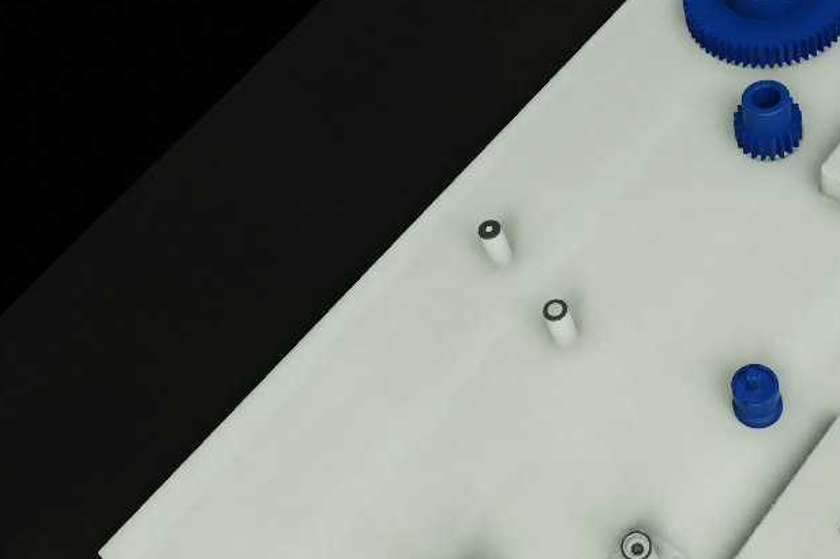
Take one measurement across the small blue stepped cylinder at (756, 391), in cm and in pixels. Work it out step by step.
True span ~ 1.9 cm
Opposite edges: (754, 364), (759, 427)
Span in pixels = sqrt((759 - 754)**2 + (427 - 364)**2) = 63 px
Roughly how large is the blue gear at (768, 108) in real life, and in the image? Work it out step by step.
True span ~ 2.5 cm
Opposite edges: (768, 80), (768, 155)
Span in pixels = 155 - 80 = 75 px
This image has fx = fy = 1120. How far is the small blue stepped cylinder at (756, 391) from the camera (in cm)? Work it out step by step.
Distance = focal length * true span / span in pixels = 1120 * 1.9 / 63 = 33.8 cm
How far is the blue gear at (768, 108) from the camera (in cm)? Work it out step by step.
Distance = focal length * true span / span in pixels = 1120 * 2.5 / 75 = 37.3 cm
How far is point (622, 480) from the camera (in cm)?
32.6
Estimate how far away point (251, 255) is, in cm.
41.6
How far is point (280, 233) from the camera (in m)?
0.419
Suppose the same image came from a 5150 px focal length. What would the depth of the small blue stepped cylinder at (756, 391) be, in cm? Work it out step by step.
Distance = focal length * true span / span in pixels = 5150 * 1.9 / 63 = 155.3 cm
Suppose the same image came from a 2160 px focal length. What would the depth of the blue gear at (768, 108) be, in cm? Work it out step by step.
Distance = focal length * true span / span in pixels = 2160 * 2.5 / 75 = 72.0 cm
